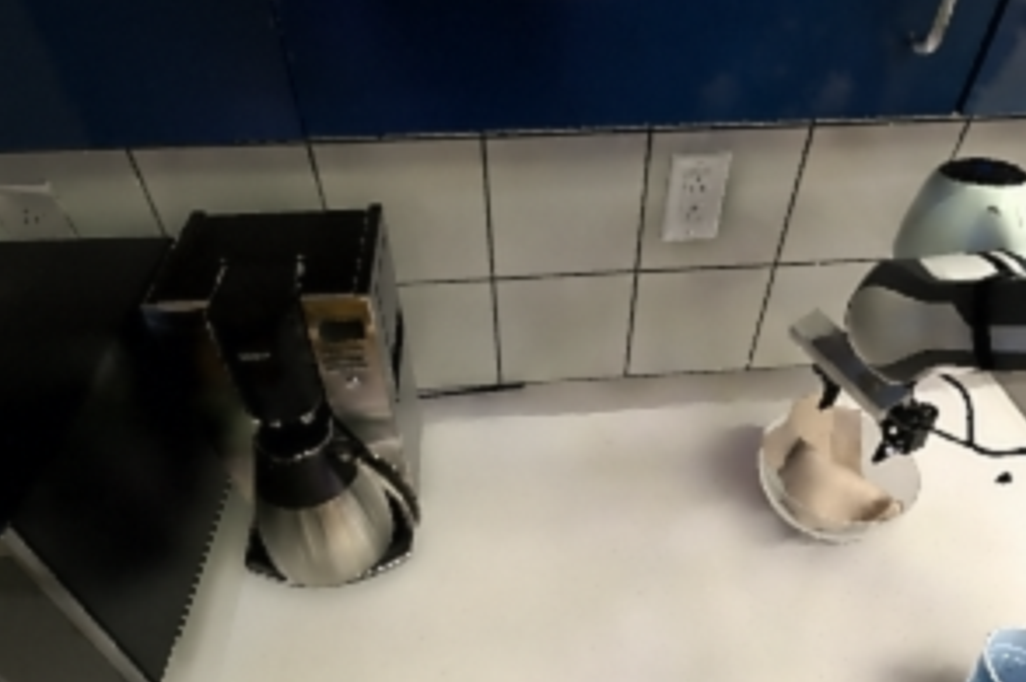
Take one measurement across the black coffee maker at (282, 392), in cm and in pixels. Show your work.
Real span ≈ 25.7 cm
Edges: (192, 409), (412, 368)
Span in the image = √((412 − 192)² + (409 − 368)²) = 224 px
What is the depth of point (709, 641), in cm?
81.4
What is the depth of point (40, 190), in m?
0.813
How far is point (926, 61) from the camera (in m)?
0.452
